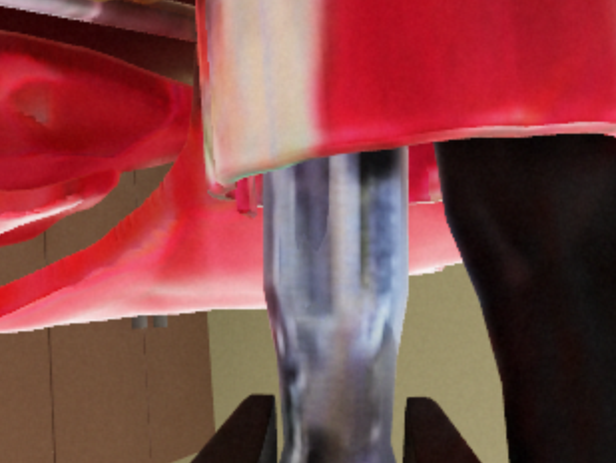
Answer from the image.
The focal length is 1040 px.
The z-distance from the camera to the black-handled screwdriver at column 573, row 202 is 9 cm.
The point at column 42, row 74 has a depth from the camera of 17 cm.
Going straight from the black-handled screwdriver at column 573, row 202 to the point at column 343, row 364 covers 3 cm.
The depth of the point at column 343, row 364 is 11 cm.
